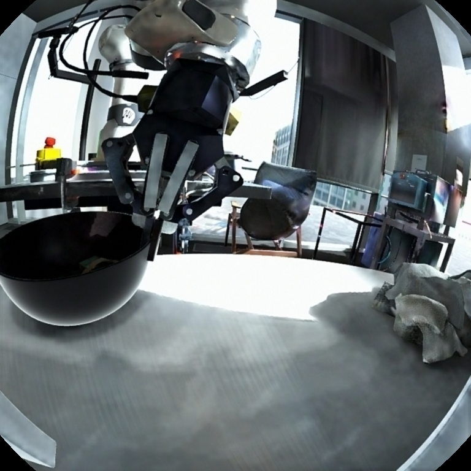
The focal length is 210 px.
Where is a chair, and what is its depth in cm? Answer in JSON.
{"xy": [277, 216], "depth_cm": 183.6}
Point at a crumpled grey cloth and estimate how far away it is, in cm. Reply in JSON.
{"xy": [437, 315], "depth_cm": 13.3}
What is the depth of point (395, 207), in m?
1.336
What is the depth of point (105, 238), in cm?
23.9
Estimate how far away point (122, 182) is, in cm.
15.0
